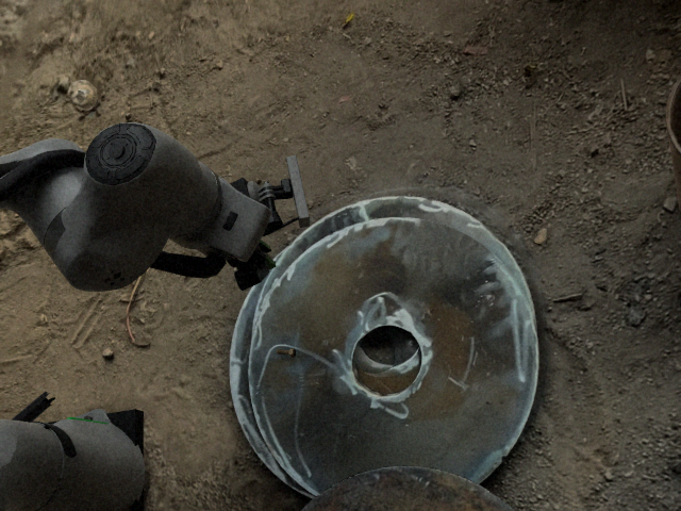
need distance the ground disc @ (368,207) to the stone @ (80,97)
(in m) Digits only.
0.56
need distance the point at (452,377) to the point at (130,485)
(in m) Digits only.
0.46
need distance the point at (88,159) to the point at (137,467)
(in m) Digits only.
0.53
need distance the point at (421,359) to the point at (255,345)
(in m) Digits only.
0.22
